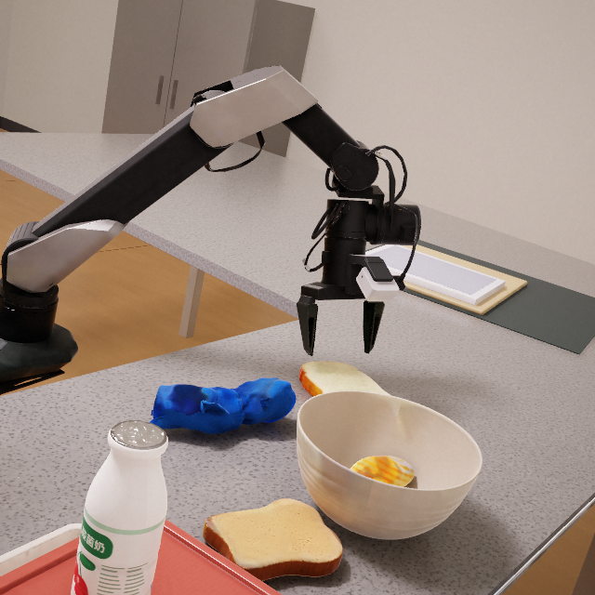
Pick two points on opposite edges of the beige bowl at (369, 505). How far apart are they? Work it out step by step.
Actual size ≈ 17.0 cm
Opposite edges: (296, 438), (466, 494)
Size in pixels = √((466 - 296)² + (494 - 438)²) = 179 px
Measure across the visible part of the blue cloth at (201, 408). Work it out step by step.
Actual size ≈ 17.8 cm
Opposite edges: (150, 412), (295, 401)
Size in pixels = √((295 - 150)² + (412 - 401)²) = 145 px
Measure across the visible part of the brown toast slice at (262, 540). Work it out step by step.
Actual size ≈ 12.1 cm
Opposite edges: (209, 544), (336, 535)
Size in pixels = √((336 - 209)² + (544 - 535)²) = 127 px
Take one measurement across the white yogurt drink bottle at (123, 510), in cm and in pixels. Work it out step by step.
Actual size ≈ 5.1 cm
Opposite edges: (84, 504), (165, 517)
Size in pixels = √((165 - 84)² + (517 - 504)²) = 82 px
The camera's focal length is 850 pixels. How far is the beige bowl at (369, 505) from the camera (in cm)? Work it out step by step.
Depth = focal length × actual size / size in pixels = 850 × 17.0 / 179 = 80.7 cm
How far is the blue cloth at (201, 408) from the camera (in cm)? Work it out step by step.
Depth = focal length × actual size / size in pixels = 850 × 17.8 / 145 = 104.3 cm
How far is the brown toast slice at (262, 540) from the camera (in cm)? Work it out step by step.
Depth = focal length × actual size / size in pixels = 850 × 12.1 / 127 = 81.0 cm
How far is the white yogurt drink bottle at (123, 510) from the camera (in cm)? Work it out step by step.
Depth = focal length × actual size / size in pixels = 850 × 5.1 / 82 = 52.9 cm
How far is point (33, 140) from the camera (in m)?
2.26
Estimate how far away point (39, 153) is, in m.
2.13
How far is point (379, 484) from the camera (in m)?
0.77
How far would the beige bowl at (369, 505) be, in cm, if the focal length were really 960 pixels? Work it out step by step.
Depth = focal length × actual size / size in pixels = 960 × 17.0 / 179 = 91.2 cm
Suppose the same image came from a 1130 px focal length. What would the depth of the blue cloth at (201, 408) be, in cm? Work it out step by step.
Depth = focal length × actual size / size in pixels = 1130 × 17.8 / 145 = 138.7 cm
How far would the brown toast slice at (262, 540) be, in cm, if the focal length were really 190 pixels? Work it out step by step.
Depth = focal length × actual size / size in pixels = 190 × 12.1 / 127 = 18.1 cm
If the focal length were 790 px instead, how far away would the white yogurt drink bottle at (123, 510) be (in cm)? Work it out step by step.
Depth = focal length × actual size / size in pixels = 790 × 5.1 / 82 = 49.1 cm
